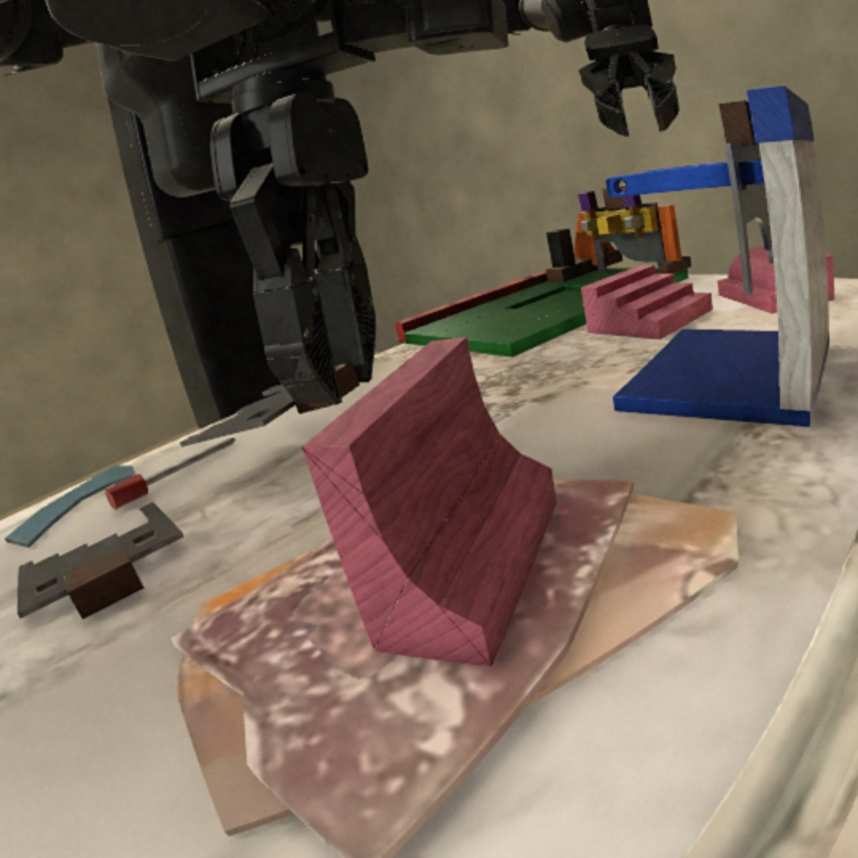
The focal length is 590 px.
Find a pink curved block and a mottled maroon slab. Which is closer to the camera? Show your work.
Pink curved block: at (446, 505), depth ~ 18.0 cm
Mottled maroon slab: at (374, 737), depth ~ 13.8 cm
Comparison: 13.8 < 18.0
Closer: mottled maroon slab
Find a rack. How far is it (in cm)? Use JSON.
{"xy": [791, 360], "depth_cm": 23.6}
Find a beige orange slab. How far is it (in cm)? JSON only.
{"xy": [663, 562], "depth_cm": 18.3}
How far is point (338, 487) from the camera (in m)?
0.15
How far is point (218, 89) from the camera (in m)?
0.28
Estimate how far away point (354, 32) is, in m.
0.25
